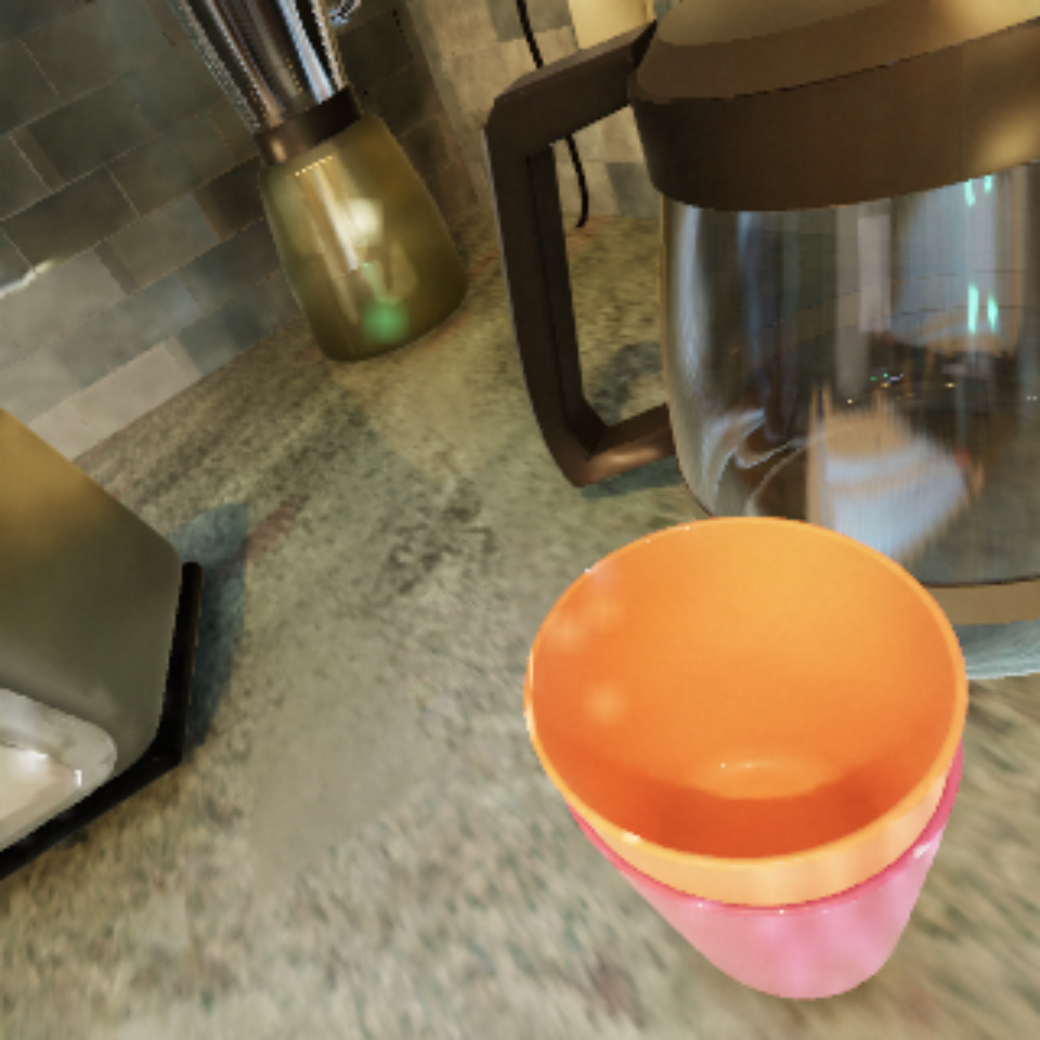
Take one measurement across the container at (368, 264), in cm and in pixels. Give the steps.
Actual size ≈ 13.0 cm
Edge pixels: (286, 278), (435, 203)
Size in pixels = √((435 - 286)² + (278 - 203)²) = 167 px
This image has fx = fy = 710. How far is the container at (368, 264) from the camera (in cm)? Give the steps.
Distance from the camera = focal length × actual size / size in pixels = 710 × 13.0 / 167 = 55.3 cm
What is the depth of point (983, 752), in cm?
20.1
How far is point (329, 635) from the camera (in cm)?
34.7
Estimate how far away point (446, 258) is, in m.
0.57
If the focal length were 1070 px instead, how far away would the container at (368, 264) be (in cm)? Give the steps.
Distance from the camera = focal length × actual size / size in pixels = 1070 × 13.0 / 167 = 83.3 cm
